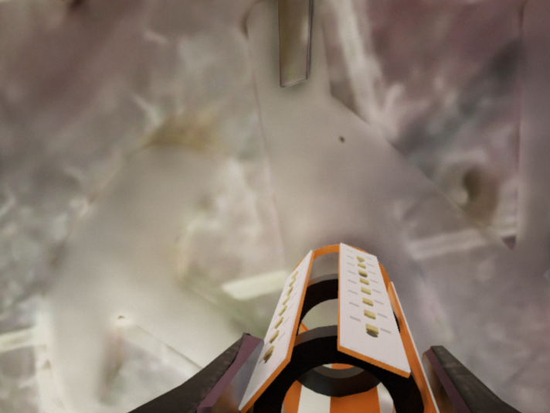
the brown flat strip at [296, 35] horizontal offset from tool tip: 2.0 centimeters left
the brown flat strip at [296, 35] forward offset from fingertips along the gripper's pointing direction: 12.6 centimeters
